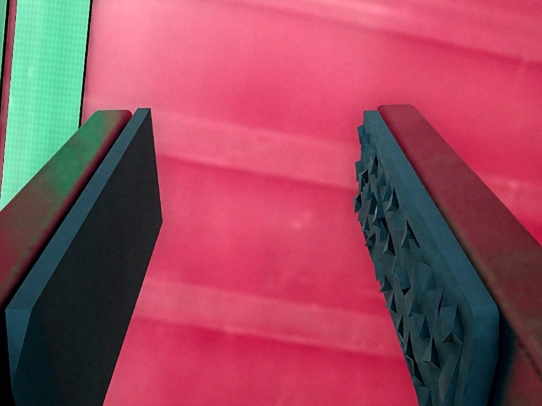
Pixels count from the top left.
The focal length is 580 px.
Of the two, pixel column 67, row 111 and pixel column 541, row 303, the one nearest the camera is pixel column 541, row 303.
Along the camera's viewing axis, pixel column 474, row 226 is 55 mm out.
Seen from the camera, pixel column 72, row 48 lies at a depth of 124 mm.
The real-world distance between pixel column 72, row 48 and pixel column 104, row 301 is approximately 79 mm.
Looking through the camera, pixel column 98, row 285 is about 61 mm away.
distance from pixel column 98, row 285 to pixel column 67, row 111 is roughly 74 mm
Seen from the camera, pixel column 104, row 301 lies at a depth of 63 mm.
